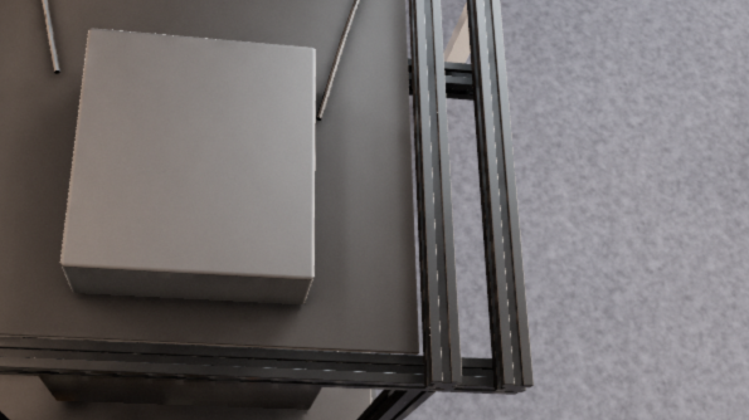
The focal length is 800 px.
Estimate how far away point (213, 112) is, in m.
0.789
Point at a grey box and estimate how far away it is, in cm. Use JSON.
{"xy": [173, 206], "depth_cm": 75.0}
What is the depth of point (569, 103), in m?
1.813
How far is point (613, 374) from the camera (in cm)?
160.4
